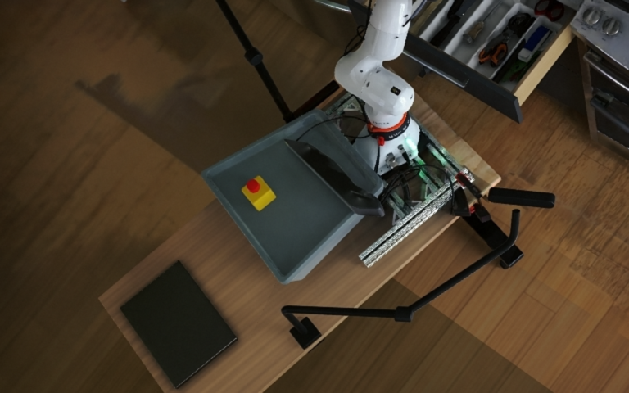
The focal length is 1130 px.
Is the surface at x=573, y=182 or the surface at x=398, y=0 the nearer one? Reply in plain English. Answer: Looks like the surface at x=398, y=0.
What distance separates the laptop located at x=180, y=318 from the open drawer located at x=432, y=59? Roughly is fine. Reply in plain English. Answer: Somewhere around 4 feet.
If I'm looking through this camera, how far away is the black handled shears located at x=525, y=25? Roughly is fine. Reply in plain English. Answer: I'd estimate 12 feet.
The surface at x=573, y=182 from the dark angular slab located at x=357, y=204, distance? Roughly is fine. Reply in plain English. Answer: roughly 4 feet
